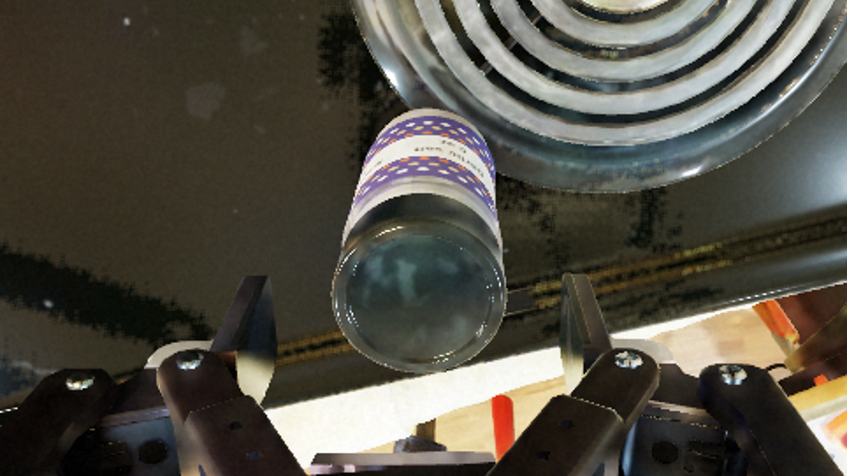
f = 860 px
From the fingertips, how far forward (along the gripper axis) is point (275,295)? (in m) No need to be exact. roughly 0.11 metres
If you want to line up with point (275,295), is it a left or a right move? left
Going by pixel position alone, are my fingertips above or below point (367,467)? above
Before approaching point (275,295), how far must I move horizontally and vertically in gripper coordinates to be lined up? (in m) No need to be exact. left: 0.06 metres; down: 0.06 metres
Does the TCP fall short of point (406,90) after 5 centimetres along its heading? yes
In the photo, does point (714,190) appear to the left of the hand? no
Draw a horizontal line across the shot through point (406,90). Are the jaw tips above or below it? below
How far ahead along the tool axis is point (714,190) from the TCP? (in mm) roughly 113 millimetres
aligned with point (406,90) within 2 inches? yes
